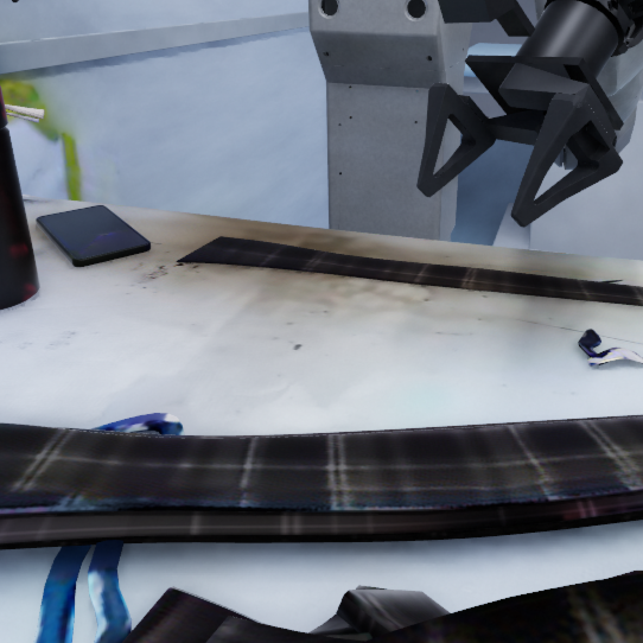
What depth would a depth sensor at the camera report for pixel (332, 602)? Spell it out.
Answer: Three hundred twenty millimetres.
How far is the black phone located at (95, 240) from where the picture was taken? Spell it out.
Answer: Seven hundred five millimetres.
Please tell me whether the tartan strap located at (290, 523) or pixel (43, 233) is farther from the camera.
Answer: Pixel (43, 233).
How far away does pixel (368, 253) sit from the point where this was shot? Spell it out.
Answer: Six hundred seventy-seven millimetres.
